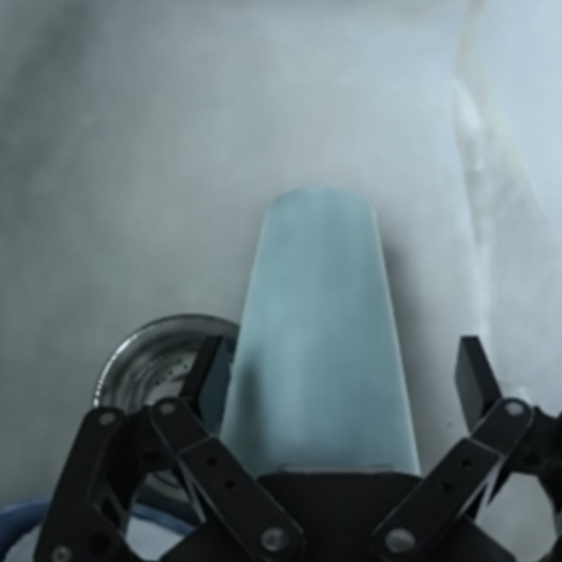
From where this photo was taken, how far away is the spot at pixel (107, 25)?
The camera's distance to the spot at pixel (107, 25) comes out to 267 mm.
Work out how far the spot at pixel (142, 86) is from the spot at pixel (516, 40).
Taking depth into account, the spot at pixel (142, 86) and the spot at pixel (516, 40) are 229 mm apart.
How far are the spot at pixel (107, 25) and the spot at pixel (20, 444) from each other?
The straight-line distance between the spot at pixel (107, 25) and the spot at pixel (20, 444) is 255 mm.
